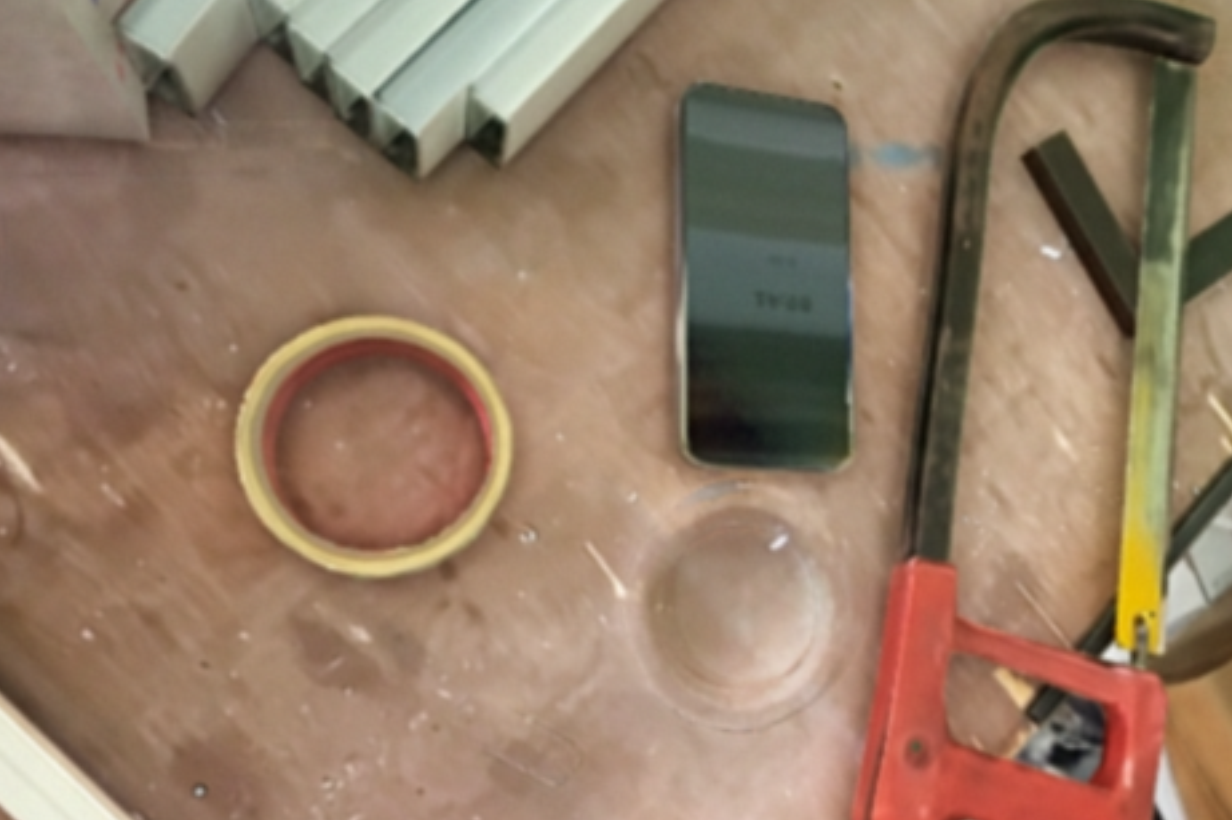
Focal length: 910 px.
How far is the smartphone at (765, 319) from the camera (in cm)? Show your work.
Physical size ≈ 16.8 cm
Opposite edges: (765, 94), (765, 472)
Apparent size = 472 − 94 = 378 px
Distance = focal length × physical size / apparent size = 910 × 16.8 / 378 = 40.4 cm
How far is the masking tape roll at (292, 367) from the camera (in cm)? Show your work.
Physical size ≈ 9.1 cm
Opposite edges: (251, 384), (497, 506)
Apparent size = √((497 − 251)² + (506 − 384)²) = 275 px
Distance = focal length × physical size / apparent size = 910 × 9.1 / 275 = 30.1 cm
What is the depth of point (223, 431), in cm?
32.8
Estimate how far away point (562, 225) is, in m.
0.374
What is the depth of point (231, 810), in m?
0.316
